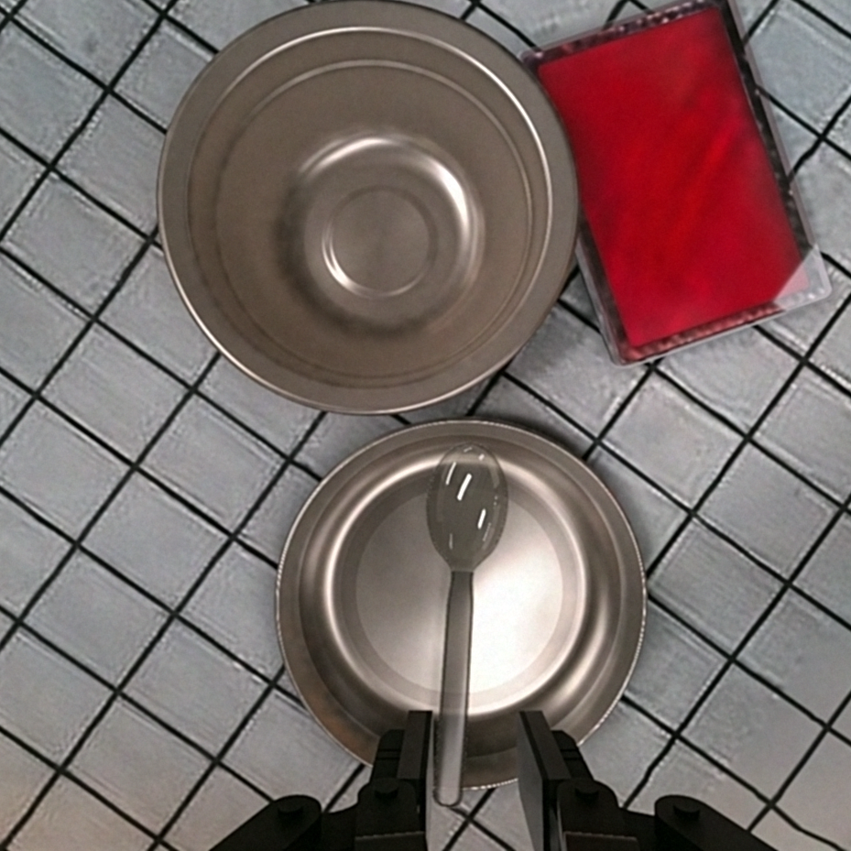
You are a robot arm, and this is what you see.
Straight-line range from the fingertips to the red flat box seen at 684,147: twenty-one centimetres.
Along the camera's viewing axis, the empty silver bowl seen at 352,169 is twenty-two centimetres out.
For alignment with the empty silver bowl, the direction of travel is left.
